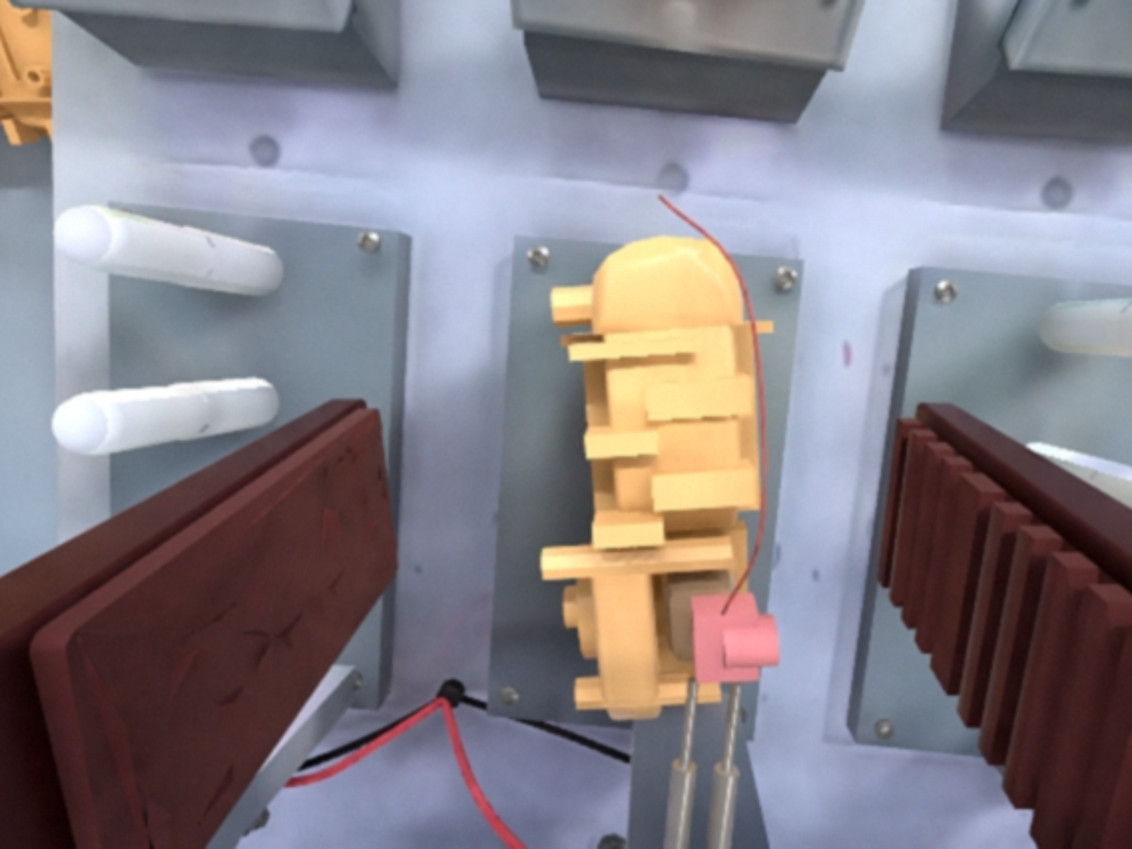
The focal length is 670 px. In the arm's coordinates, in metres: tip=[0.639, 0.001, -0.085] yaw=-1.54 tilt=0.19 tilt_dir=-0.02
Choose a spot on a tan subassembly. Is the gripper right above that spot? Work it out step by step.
Tan subassembly: at (642, 555)
Spot straight below the gripper: (639, 473)
Error right in the picture ≈ 0.001 m
Error up in the picture ≈ -0.012 m
Picture right, in the arm's axes = (cos(yaw), sin(yaw)) = (cos(-1.54), sin(-1.54)) = (0.031, -1.000)
Picture up, in the arm's axes = (-sin(yaw), cos(yaw)) = (1.000, 0.031)
Move = error right * picture right + error up * picture up = 0.001 * (0.031, -1.000) + (-0.012) * (1.000, 0.031) = (-0.012, -0.001) m
Goal = tip + move = (0.639, 0.001) + (-0.012, -0.001) = (0.627, 0.000) m
Length of the move = sqrt((-0.012)^2 + (-0.001)^2) = 0.012 m
Lined up (within 0.02 m)? 0.012 < 0.02, so yes
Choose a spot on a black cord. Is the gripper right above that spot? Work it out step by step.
Black cord: at (457, 690)
Spot straight below the gripper: (639, 473)
Error right in the picture ≈ -0.048 m
Error up in the picture ≈ -0.074 m
Picture right, in the arm's axes = (cos(yaw), sin(yaw)) = (cos(-1.54), sin(-1.54)) = (0.031, -1.000)
Picture up, in the arm's axes = (-sin(yaw), cos(yaw)) = (1.000, 0.031)
Move = error right * picture right + error up * picture up = -0.048 * (0.031, -1.000) + (-0.074) * (1.000, 0.031) = (-0.075, 0.046) m
Goal = tip + move = (0.639, 0.001) + (-0.075, 0.046) = (0.564, 0.047) m
Length of the move = sqrt((-0.075)^2 + 0.046^2) = 0.088 m
Lined up (within 0.02 m)? 0.088 >= 0.02, so no
